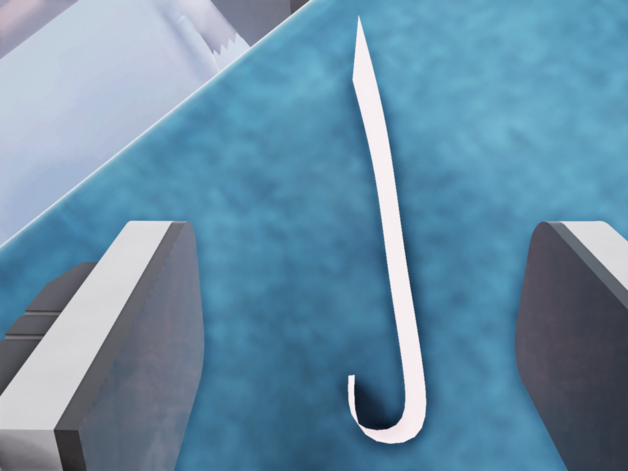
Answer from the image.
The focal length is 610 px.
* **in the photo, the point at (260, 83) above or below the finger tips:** Above.
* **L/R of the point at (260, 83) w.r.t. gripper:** Left.
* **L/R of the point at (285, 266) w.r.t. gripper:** Left.
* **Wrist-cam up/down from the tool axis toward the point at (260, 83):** Up.
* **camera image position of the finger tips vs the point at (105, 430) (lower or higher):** Higher.
